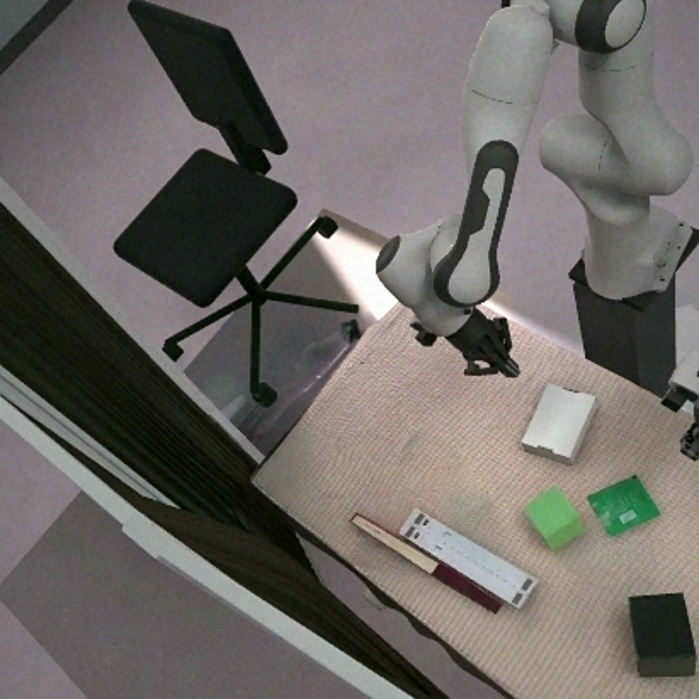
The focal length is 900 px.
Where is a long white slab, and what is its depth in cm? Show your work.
Pixel: (424, 526)
Edge pixels: (406, 521), (529, 595)
Size in pixels = √((529 - 406)² + (595 - 521)²) = 144 px
Real size ≈ 26.2 cm
Distance = focal length × real size / size in pixels = 900 × 26.2 / 144 = 163.8 cm
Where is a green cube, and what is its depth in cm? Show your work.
Pixel: (545, 517)
Edge pixels: (538, 496), (569, 540)
Size in pixels = √((569 - 538)² + (540 - 496)²) = 54 px
Real size ≈ 9.5 cm
Distance = focal length × real size / size in pixels = 900 × 9.5 / 54 = 158.3 cm
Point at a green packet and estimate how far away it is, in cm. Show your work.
Pixel: (623, 514)
Edge pixels: (598, 516), (647, 495)
Size in pixels = √((647 - 598)² + (516 - 495)²) = 53 px
Real size ≈ 9.2 cm
Distance = focal length × real size / size in pixels = 900 × 9.2 / 53 = 156.2 cm
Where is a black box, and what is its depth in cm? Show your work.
Pixel: (667, 611)
Edge pixels: (655, 595), (669, 676)
Size in pixels = √((669 - 655)² + (676 - 595)²) = 82 px
Real size ≈ 13.2 cm
Distance = focal length × real size / size in pixels = 900 × 13.2 / 82 = 144.9 cm
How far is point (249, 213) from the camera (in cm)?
256.5
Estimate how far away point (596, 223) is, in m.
1.606
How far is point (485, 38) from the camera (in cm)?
123.5
